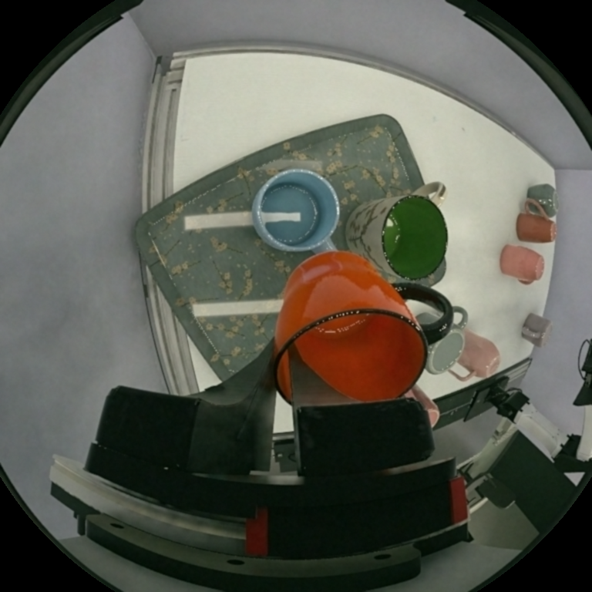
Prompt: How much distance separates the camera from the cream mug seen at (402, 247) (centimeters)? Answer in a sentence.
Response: Measured from the camera, the cream mug seen at (402, 247) is 34.4 cm away.

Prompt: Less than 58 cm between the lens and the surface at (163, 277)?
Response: yes

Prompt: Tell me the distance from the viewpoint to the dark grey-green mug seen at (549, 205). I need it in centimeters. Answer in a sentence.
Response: The range from the camera to the dark grey-green mug seen at (549, 205) is 32.8 cm.

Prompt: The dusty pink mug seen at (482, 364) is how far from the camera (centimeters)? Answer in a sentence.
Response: In camera coordinates, the dusty pink mug seen at (482, 364) has a depth of 36.4 cm.

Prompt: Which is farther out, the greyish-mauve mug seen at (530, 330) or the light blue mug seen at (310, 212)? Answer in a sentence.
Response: Of the greyish-mauve mug seen at (530, 330) and the light blue mug seen at (310, 212), the one with the larger depth is the greyish-mauve mug.

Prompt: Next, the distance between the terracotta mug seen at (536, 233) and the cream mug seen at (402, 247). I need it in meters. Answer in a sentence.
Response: As the crow flies, the terracotta mug seen at (536, 233) to the cream mug seen at (402, 247) is 0.423 m.

